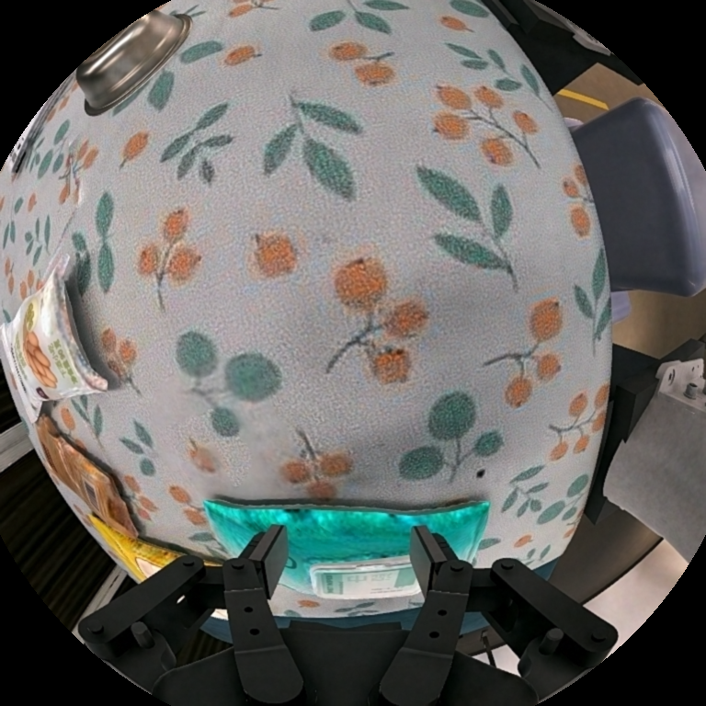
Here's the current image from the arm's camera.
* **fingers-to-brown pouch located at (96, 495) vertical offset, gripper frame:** down: 1.4 inches
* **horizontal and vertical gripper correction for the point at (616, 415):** right: 9.5 inches, up: 1.7 inches
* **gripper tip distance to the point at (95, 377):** 7.9 inches
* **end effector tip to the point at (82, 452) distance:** 11.7 inches
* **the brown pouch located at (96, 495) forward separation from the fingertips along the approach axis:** 1.8 inches
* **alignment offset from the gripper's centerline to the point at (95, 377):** left: 7.2 inches, up: 3.1 inches
